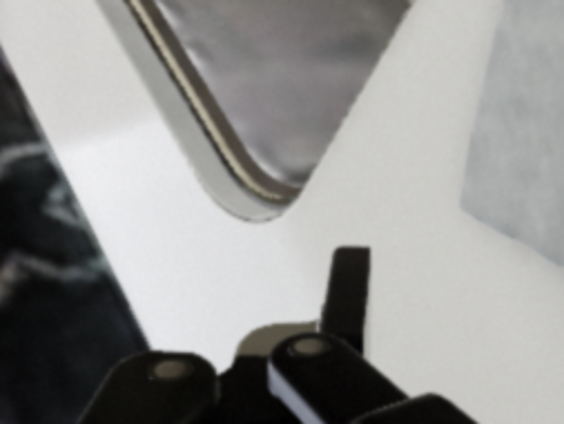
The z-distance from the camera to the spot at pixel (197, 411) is 10.7 cm.
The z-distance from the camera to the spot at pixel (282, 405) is 11.4 cm.
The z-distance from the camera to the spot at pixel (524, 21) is 26.5 cm.
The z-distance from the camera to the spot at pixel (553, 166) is 26.6 cm.
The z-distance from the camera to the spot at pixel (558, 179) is 26.5 cm.
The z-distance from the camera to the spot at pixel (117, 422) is 10.2 cm.
